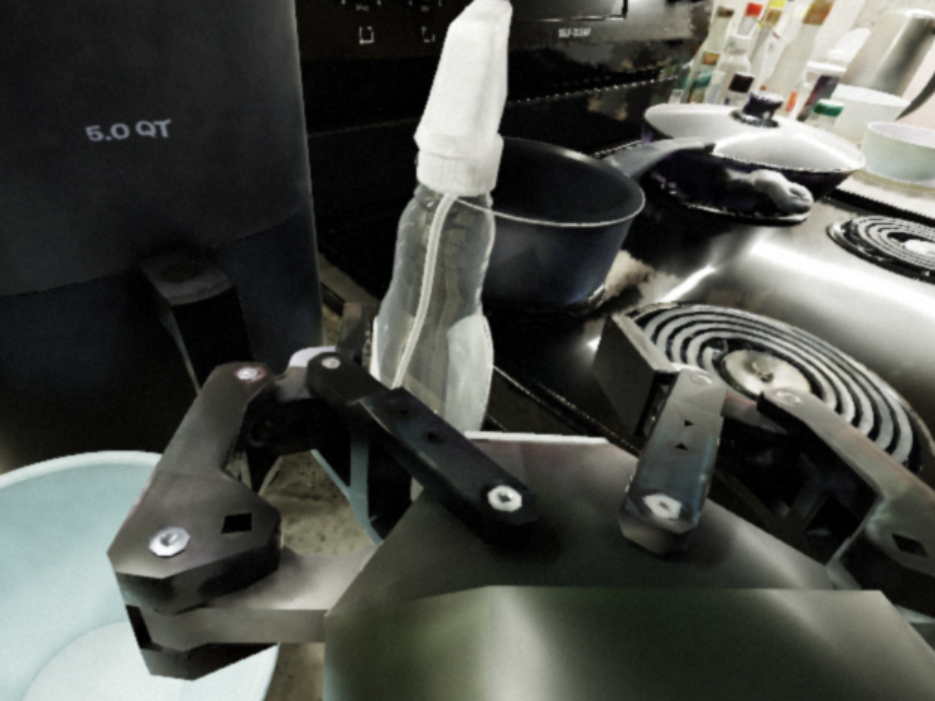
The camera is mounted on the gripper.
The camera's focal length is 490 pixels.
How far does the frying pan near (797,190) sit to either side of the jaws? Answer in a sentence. The off-center distance of the frying pan near (797,190) from the gripper centerline is 329 mm to the right.
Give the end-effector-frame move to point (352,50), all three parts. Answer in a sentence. The end effector reaches point (352,50) with its fingertips after moving 66 mm to the left, 92 mm up and 345 mm forward.
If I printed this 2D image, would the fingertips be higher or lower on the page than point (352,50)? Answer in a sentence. The fingertips are lower in the 2D image.
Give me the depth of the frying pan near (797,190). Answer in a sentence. The frying pan near (797,190) is at a depth of 443 mm.
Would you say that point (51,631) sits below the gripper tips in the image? Yes.
